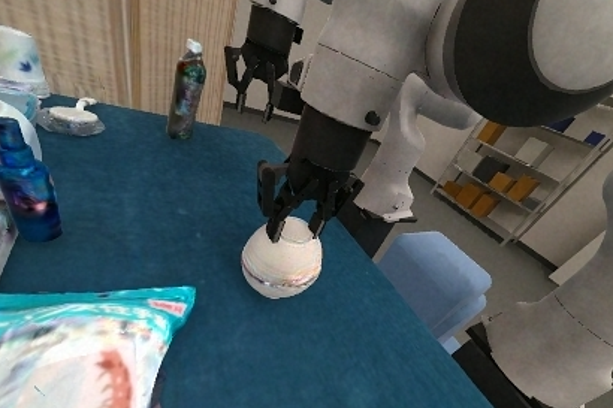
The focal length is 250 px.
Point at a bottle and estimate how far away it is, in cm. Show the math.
Pixel: (187, 82)
Edges: (180, 137), (194, 51)
Size in pixels = √((194 - 180)² + (137 - 51)²) = 87 px
Actual size ≈ 21.0 cm
Depth = focal length · actual size / size in pixels = 250 · 21.0 / 87 = 60.3 cm
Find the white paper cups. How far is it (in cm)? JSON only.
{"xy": [21, 62], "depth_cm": 52.6}
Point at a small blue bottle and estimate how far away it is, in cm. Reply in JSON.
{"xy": [35, 223], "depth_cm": 29.2}
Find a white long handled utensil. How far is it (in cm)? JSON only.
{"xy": [69, 124], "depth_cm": 48.5}
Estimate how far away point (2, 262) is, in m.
0.269
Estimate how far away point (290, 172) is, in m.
0.261
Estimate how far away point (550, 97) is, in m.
0.128
